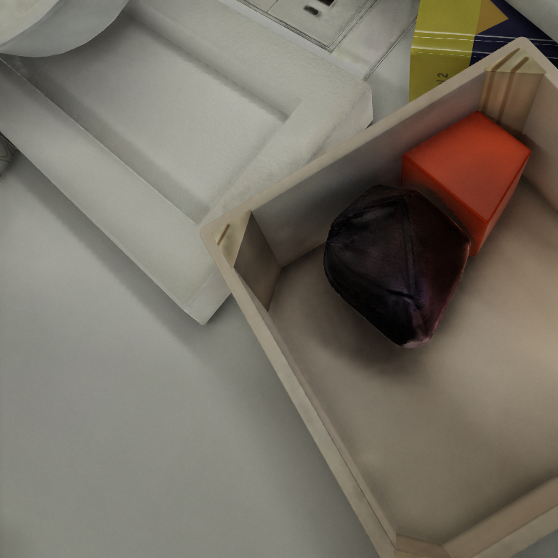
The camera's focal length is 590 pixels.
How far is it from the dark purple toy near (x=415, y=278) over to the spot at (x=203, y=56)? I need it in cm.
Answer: 15.5
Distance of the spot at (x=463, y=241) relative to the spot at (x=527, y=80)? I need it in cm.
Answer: 5.9
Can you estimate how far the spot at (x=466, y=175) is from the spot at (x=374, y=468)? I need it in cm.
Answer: 11.3
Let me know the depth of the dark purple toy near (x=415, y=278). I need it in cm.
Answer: 21.0
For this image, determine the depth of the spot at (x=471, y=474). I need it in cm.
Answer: 21.4
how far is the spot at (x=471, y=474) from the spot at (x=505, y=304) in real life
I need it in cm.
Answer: 6.6
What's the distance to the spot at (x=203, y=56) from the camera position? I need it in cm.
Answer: 28.3
